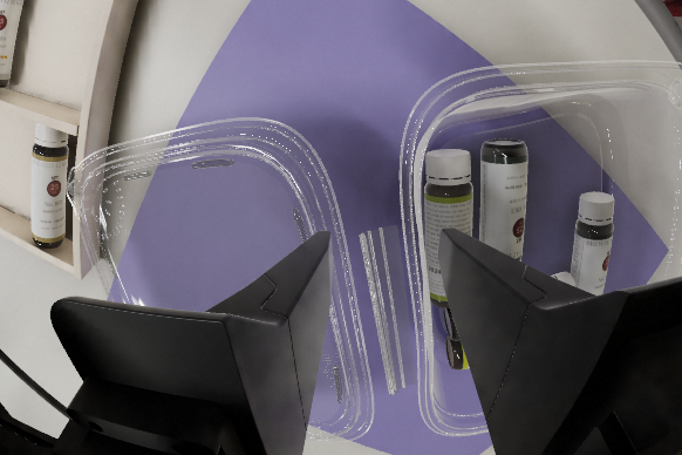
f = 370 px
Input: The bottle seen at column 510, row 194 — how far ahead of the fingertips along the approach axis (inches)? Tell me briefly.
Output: Around 2.1 in to go.
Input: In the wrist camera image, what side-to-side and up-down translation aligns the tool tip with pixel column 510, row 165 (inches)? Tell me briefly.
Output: The move is 2.5 in right and 0.3 in up.
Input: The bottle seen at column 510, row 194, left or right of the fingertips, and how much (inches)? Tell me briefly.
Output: Best guess: 2.6 in right.
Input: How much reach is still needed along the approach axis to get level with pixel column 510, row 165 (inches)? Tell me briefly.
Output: Still 2.2 in.
